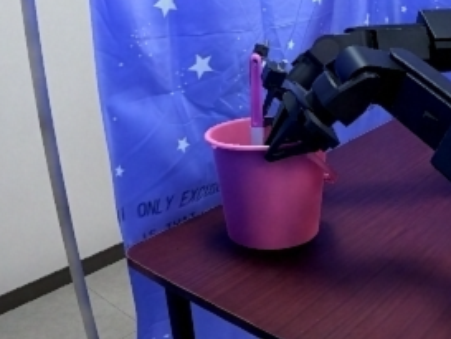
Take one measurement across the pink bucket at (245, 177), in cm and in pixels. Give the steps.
Real size ≈ 17.7 cm
Edge pixels: (221, 193), (330, 166)
Size in the image = √((330 - 221)² + (193 - 166)²) = 112 px
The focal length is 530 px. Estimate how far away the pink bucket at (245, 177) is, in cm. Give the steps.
Depth = focal length × real size / size in the image = 530 × 17.7 / 112 = 83.8 cm
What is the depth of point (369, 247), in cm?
83.3
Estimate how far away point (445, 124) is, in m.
0.62
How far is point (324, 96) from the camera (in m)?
0.68
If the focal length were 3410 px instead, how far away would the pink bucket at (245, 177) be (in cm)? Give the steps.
Depth = focal length × real size / size in the image = 3410 × 17.7 / 112 = 538.9 cm
